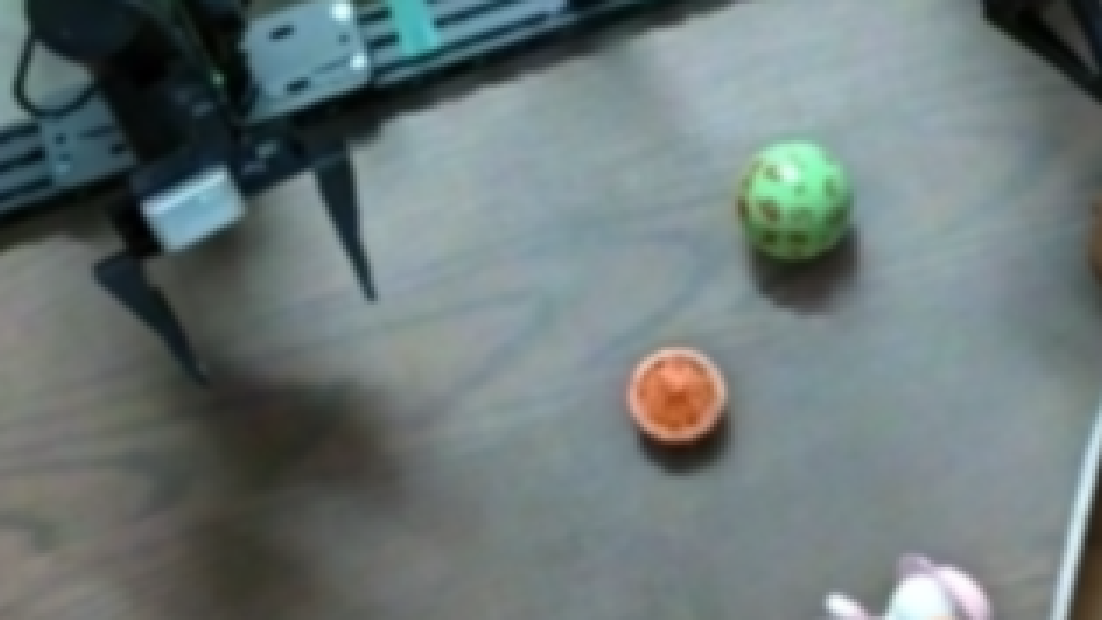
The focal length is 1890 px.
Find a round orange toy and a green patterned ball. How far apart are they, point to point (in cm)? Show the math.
Round orange toy: pixel (690, 411), depth ≈ 103.4 cm
Green patterned ball: pixel (806, 197), depth ≈ 104.5 cm
Difference across the image ≈ 13.3 cm
Depth difference = 104.5 - 103.4 = 1.1 cm
Total distance = sqrt(difference across the image^2 + depth difference^2) = sqrt(13.3^2 + 1.1^2) = 13.3 cm
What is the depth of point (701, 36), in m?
1.17
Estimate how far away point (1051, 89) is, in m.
1.14
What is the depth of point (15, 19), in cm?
212.4
